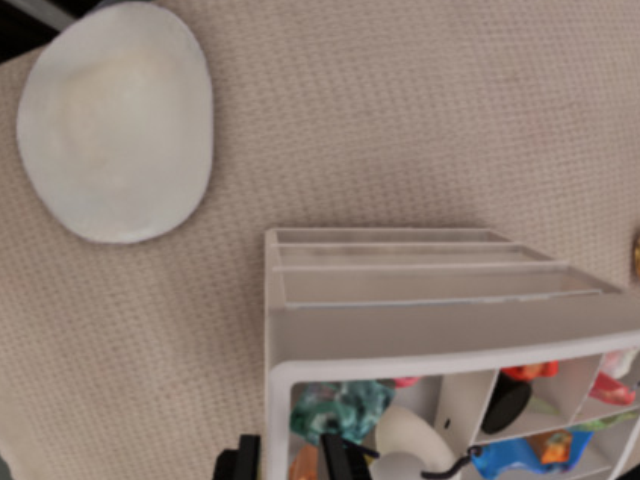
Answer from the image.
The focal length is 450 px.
how far till the fingertips are even with the white round plate seen at x=129, y=179
Options: 10.0 inches | 17.5 inches
10.0 inches
In the direction the fingers point, how far is the surface at x=416, y=31 ahead of the jaws?
Options: 18.2 inches | 10.3 inches
10.3 inches
In the wrist camera's image, what's the vertical gap between the white round plate seen at x=129, y=179 and the gripper's pointing direction?
Options: up by 3.0 inches | down by 3.0 inches
up by 3.0 inches
The gripper needs to line up with the white round plate seen at x=129, y=179; what side-to-side move does that take?
Options: left by 5.0 inches | right by 5.0 inches
left by 5.0 inches
I need to line up with the surface at x=522, y=5. How far sideways?
Options: right by 9.2 inches | left by 9.2 inches
right by 9.2 inches
How far are the pincers' tips from the surface at x=415, y=229?
Options: 11.1 inches | 3.2 inches | 4.9 inches | 7.3 inches
11.1 inches
how far left or right do the fingers have to go to be in line with the surface at x=416, y=31
Options: left by 4.7 inches | right by 4.7 inches
right by 4.7 inches
